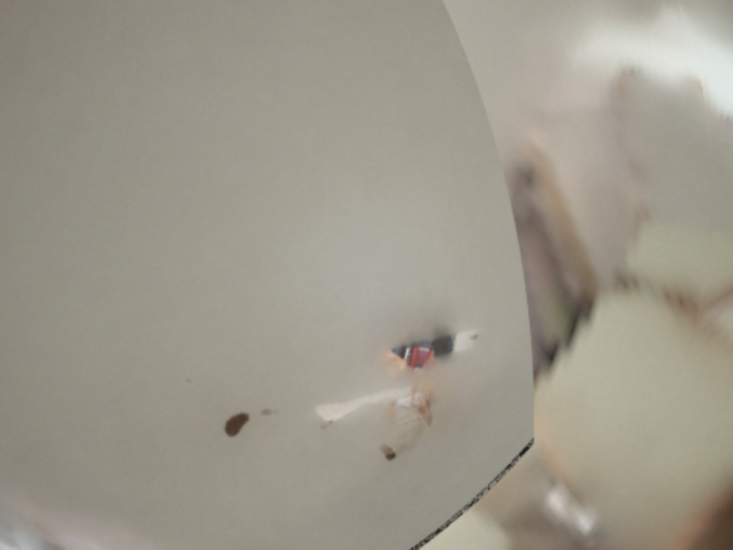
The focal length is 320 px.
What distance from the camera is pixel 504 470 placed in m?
1.179
